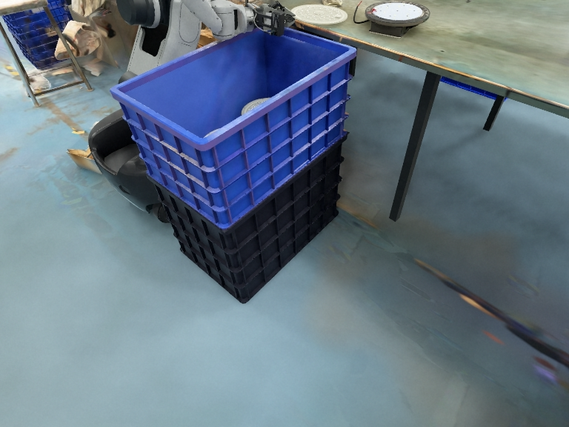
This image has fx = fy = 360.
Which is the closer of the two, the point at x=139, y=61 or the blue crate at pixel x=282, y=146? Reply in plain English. The blue crate at pixel x=282, y=146, I think.
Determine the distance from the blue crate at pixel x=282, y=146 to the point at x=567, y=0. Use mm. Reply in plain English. Roughly 1174 mm in a straight line.
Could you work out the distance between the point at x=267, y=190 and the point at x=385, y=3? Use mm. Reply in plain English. 748 mm
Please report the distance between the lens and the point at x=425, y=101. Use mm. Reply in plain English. Around 1194 mm.
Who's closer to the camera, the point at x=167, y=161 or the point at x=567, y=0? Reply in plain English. It's the point at x=167, y=161.
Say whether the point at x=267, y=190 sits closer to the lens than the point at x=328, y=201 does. Yes
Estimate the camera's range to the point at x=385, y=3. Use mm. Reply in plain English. That's 1199 mm.
